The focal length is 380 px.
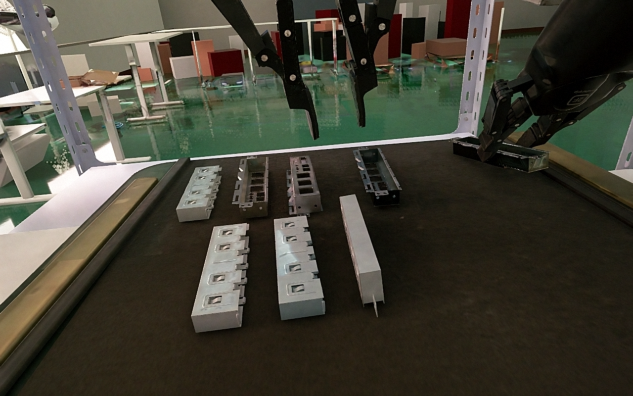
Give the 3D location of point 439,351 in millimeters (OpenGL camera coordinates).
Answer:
(74, -92, -225)

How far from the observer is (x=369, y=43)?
0.777 feet

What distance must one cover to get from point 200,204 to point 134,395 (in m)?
0.203

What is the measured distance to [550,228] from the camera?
0.333 meters

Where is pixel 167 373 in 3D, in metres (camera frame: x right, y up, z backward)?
(-0.088, -0.104, -0.223)

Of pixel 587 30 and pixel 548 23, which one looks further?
pixel 548 23

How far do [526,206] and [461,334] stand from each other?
0.637 feet

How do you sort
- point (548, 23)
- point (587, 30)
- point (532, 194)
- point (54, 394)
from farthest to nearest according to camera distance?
1. point (532, 194)
2. point (548, 23)
3. point (587, 30)
4. point (54, 394)

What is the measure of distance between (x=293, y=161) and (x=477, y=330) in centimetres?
29.9

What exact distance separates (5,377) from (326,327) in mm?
192

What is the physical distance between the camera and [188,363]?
22.9 cm

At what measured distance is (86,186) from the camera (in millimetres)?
812

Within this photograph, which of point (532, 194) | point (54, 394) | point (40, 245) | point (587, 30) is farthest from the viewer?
point (40, 245)

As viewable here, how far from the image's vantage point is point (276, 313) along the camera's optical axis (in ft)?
0.858

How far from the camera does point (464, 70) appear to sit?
93.4 centimetres

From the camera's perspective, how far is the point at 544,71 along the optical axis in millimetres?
308

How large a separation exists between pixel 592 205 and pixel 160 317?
1.305ft

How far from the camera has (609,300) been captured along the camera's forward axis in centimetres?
25.3

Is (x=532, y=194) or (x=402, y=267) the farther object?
(x=532, y=194)

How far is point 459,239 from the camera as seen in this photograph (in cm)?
32.7

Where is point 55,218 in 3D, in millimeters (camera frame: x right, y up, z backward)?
(-473, -36, -682)

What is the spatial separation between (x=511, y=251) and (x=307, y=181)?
9.22 inches

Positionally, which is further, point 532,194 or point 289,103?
point 532,194
